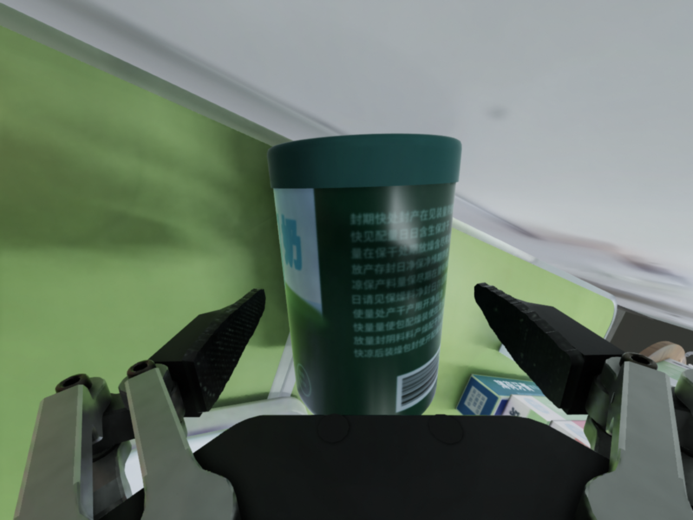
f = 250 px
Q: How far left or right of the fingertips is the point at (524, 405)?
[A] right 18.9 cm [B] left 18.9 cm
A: [A]
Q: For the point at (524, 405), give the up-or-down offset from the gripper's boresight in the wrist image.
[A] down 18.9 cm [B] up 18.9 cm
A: [A]
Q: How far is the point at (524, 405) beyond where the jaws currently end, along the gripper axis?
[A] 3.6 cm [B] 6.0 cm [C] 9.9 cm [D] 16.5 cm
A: [C]
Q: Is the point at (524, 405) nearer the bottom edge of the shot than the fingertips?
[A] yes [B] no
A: [A]
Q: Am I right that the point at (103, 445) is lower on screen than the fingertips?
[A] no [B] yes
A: [B]
